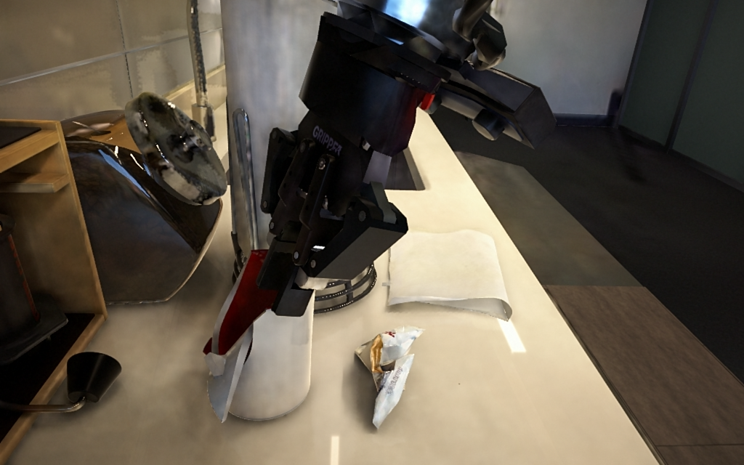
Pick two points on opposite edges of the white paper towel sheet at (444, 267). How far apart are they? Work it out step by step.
Real span ≈ 13.6 cm
Endpoints: (390, 261), (501, 275)
Apparent span = √((501 - 390)² + (275 - 261)²) = 112 px
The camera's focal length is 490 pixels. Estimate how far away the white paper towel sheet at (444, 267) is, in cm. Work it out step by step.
Distance from the camera = focal length · real span / apparent span = 490 · 13.6 / 112 = 59.5 cm
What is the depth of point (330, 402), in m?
0.406
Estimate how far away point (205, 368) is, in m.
0.435
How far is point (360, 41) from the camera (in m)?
0.246
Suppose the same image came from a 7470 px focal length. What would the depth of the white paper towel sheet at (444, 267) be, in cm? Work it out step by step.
Distance from the camera = focal length · real span / apparent span = 7470 · 13.6 / 112 = 907.1 cm
